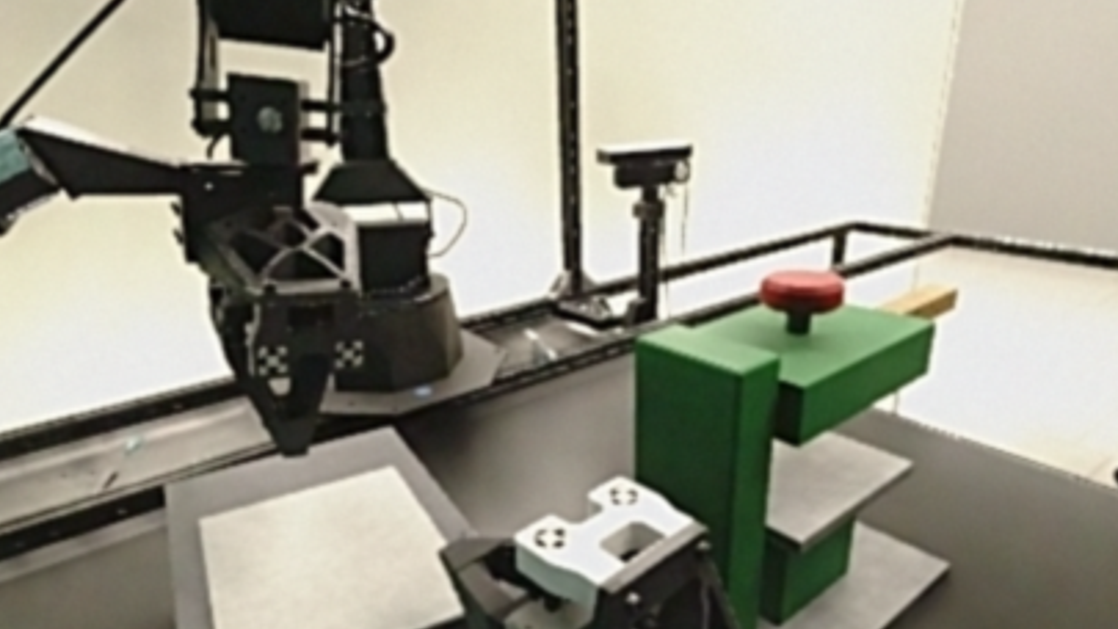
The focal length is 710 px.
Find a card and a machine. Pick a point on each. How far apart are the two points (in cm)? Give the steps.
Card: pixel (296, 558), depth ≈ 32.1 cm
Machine: pixel (699, 448), depth ≈ 30.6 cm
Gap in the image plane ≈ 18.6 cm
Depth gap = 32.1 - 30.6 = 1.5 cm
Straight-line distance = sqrt(gap in the image plane^2 + depth gap^2) = sqrt(18.6^2 + 1.5^2) = 18.7 cm
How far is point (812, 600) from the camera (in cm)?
38.5
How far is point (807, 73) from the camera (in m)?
1.474
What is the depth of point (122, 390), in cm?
86.0
